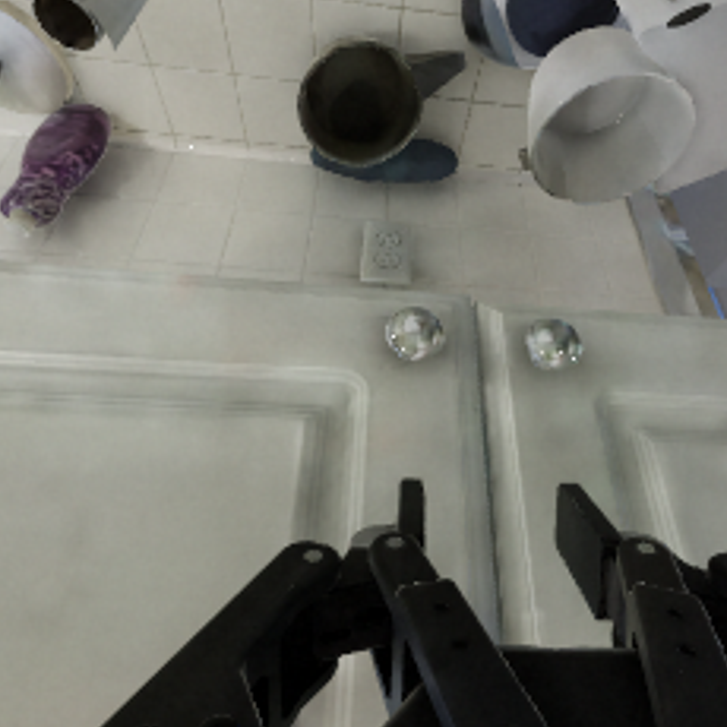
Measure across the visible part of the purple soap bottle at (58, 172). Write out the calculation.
Physical span ≈ 8.8 cm
Edge pixels: (25, 147), (77, 186)
Span in pixels = √((77 − 25)² + (186 − 147)²) = 65 px
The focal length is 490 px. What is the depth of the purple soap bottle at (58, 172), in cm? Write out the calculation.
Depth = focal length × physical span ÷ span in pixels = 490 × 8.8 ÷ 65 = 66.3 cm
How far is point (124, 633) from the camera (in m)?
0.188
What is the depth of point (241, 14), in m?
0.612
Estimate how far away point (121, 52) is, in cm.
65.2
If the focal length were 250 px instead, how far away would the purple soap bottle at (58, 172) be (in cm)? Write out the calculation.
Depth = focal length × physical span ÷ span in pixels = 250 × 8.8 ÷ 65 = 33.8 cm
